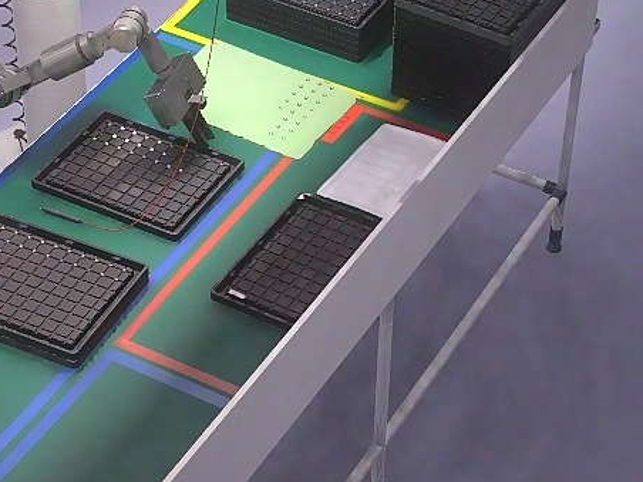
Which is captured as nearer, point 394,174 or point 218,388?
point 218,388

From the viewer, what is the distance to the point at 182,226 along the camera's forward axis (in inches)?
152.34

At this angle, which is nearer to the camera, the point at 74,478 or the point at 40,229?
the point at 74,478

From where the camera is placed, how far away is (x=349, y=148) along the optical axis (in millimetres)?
4111

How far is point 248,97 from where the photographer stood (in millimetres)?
4240

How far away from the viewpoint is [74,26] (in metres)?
4.397

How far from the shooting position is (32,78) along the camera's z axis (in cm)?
394.8

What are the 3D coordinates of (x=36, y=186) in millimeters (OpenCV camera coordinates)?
(-613, -116, 3977)

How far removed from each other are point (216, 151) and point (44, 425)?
851mm

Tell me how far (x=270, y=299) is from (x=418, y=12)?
30.91 inches

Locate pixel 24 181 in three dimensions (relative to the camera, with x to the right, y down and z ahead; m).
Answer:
(-0.642, -0.129, 4.008)

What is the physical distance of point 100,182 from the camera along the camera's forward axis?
3981 mm

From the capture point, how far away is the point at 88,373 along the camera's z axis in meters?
3.578

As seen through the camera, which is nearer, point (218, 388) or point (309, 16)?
point (218, 388)

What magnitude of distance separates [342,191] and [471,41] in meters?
0.442

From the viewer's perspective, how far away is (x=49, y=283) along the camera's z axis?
371.0cm

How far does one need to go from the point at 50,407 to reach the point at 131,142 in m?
0.794
